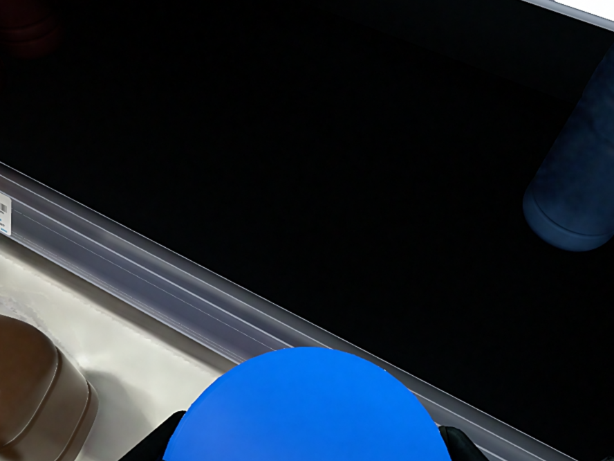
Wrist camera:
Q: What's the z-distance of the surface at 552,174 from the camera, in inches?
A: 17.7 inches.
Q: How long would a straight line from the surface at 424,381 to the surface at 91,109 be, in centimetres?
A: 40.3 centimetres.
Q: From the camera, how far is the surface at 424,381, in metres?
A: 0.427 metres.
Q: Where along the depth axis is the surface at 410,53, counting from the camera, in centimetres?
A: 62.9 centimetres.
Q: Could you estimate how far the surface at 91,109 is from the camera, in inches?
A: 22.3 inches.
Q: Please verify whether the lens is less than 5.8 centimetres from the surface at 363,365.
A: No.
